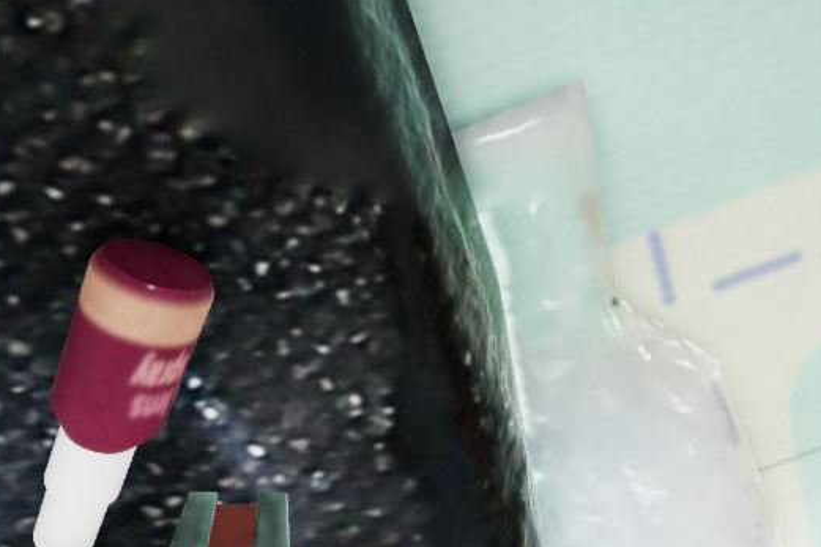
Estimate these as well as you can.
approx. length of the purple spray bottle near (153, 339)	5.3 cm
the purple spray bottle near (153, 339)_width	2.9 cm
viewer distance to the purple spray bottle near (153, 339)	16.8 cm
